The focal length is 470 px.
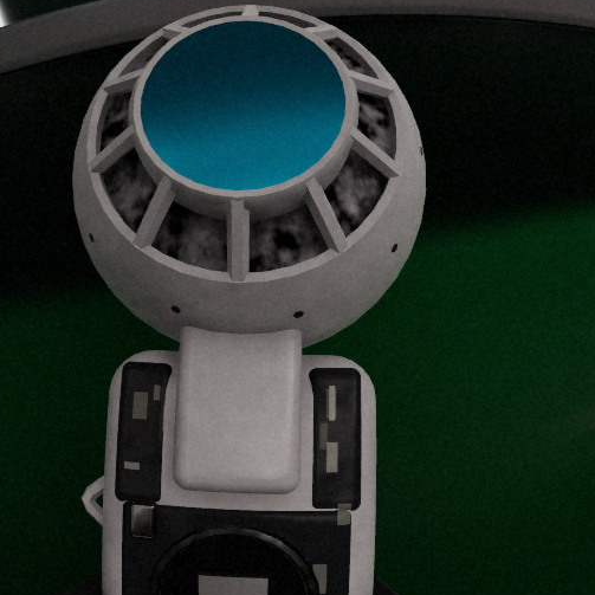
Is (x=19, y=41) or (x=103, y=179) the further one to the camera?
(x=19, y=41)

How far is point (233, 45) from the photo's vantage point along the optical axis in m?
0.059

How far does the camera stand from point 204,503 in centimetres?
6.4

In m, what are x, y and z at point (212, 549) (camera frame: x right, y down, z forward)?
(-0.012, 0.037, 0.062)

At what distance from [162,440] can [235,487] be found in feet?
0.043

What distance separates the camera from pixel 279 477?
0.208ft

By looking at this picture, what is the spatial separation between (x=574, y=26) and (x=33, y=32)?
340mm

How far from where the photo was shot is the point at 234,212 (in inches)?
2.23

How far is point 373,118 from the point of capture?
67mm

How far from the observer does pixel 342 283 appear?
0.218 feet

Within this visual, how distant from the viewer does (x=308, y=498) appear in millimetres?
66

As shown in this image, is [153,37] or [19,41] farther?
[19,41]

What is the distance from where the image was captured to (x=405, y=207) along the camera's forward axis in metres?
0.068

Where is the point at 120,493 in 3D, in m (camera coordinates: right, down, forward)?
(-0.026, 0.030, 0.063)

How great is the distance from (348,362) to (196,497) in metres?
0.032

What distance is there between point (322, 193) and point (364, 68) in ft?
0.091
